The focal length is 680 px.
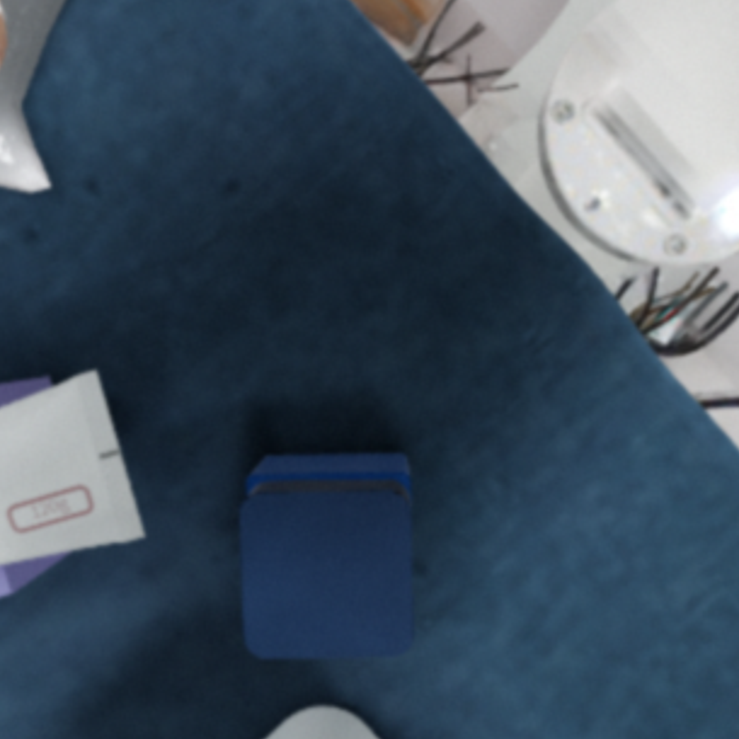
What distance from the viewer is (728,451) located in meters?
0.291

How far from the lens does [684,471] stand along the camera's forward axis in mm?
292

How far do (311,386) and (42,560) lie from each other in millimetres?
122

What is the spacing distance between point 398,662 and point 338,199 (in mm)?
203

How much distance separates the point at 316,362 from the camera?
0.957 ft

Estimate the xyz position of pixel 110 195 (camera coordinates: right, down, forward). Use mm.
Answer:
(-111, -75, 288)

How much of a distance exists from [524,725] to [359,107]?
0.909ft

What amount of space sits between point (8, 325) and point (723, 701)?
1.154 ft

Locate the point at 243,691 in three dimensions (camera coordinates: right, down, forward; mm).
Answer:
(-56, 143, 303)

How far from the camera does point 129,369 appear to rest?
293 mm

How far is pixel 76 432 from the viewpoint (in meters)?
0.220

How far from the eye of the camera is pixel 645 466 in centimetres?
29.2

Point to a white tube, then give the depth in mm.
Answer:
[37,476], 220 mm

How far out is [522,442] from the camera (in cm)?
29.2

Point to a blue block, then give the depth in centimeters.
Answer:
[323, 568], 24.0 centimeters

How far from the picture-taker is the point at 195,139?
0.286 metres
